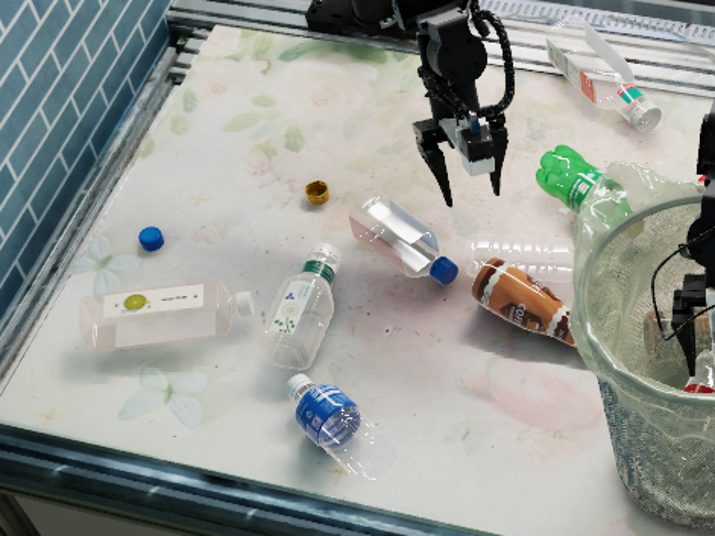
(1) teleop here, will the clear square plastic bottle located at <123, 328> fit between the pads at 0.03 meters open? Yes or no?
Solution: no
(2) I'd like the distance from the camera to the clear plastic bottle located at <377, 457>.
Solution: 1.80 meters
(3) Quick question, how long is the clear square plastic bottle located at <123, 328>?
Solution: 0.19 meters
